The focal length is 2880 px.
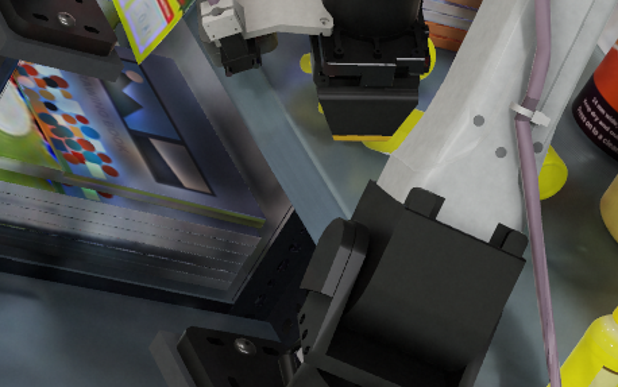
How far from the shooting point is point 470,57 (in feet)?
4.435

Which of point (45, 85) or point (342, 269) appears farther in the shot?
point (45, 85)

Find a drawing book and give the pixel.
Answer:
(230, 256)

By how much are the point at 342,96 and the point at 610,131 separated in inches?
12.40

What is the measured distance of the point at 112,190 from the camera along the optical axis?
2.268 meters

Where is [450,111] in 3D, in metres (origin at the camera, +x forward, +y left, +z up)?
(1.345, -0.066, 0.038)

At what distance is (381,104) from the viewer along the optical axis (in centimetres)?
169.6

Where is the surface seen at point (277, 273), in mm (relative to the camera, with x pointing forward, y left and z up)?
(2356, 26, -65)

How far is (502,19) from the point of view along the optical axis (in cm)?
133.6

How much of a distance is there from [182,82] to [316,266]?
3.695ft

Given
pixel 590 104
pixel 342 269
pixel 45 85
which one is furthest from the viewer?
pixel 45 85

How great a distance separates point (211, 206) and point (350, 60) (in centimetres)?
67.1

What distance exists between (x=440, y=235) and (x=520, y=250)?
0.132 ft

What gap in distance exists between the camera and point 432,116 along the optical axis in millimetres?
1359

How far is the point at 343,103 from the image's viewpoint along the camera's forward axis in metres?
1.692

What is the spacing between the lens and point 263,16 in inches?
65.81

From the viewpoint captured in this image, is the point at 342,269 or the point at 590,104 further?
the point at 590,104

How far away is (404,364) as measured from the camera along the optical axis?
4.501ft
